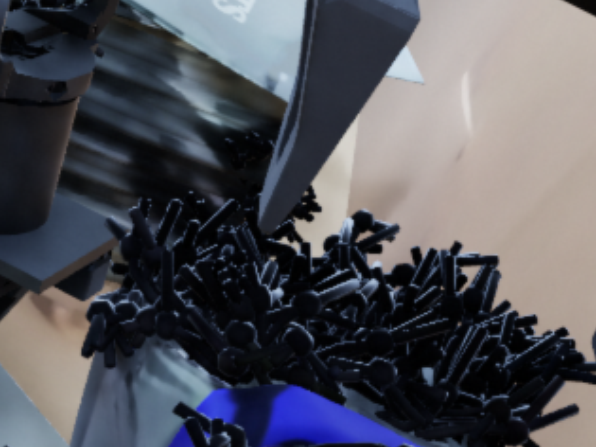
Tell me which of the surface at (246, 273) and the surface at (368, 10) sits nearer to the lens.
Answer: surface at (368, 10)
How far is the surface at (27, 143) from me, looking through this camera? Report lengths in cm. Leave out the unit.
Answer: 54.6
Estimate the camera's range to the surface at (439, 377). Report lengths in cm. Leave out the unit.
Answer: 49.7
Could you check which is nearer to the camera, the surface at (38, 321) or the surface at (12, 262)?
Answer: surface at (12, 262)
